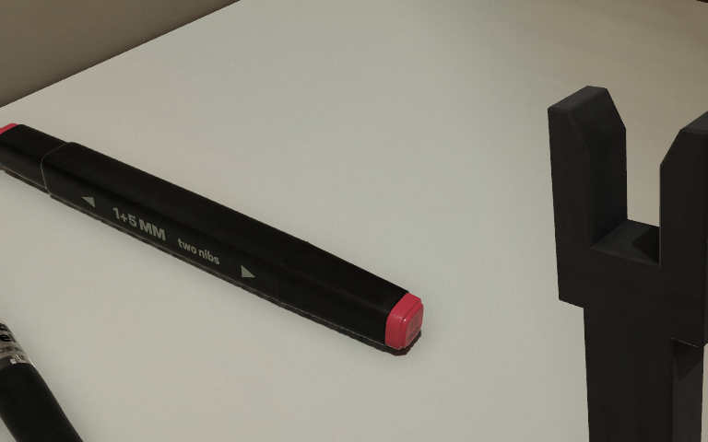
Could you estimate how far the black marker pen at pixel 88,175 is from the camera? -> 248 millimetres.
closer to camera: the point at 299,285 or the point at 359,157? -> The point at 299,285.
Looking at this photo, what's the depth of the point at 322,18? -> 380 millimetres.
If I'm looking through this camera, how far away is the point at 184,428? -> 193 millimetres.
